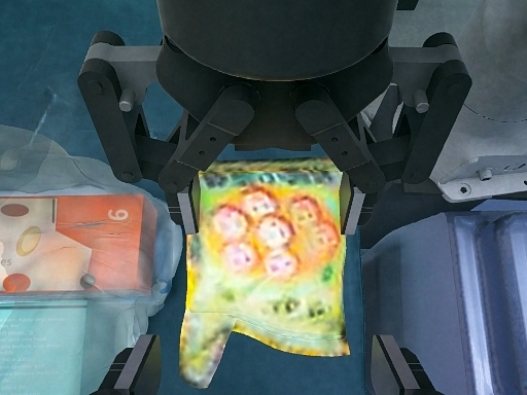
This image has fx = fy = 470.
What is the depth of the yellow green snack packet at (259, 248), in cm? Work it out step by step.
Real span ≈ 9.6 cm
Opposite edges: (257, 159), (263, 343)
Apparent span = √((263 - 257)² + (343 - 159)²) = 184 px
Depth = focal length · real span / apparent span = 470 · 9.6 / 184 = 24.5 cm
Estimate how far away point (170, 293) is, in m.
0.548
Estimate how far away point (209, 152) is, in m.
0.182
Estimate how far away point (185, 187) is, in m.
0.214
